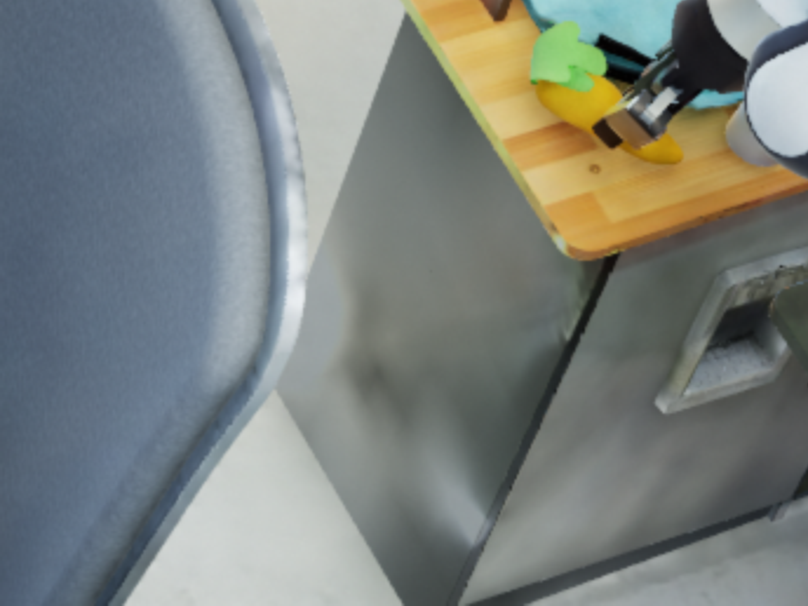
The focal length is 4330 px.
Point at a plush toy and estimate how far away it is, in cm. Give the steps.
Pixel: (569, 88)
Opposite edges: (547, 109), (602, 54)
Apparent size = √((602 - 547)² + (109 - 54)²) = 78 px
True size ≈ 5.4 cm
Distance = focal length × true size / apparent size = 4330 × 5.4 / 78 = 299.8 cm
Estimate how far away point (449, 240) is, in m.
3.216
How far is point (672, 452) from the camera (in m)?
3.360
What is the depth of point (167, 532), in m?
2.389
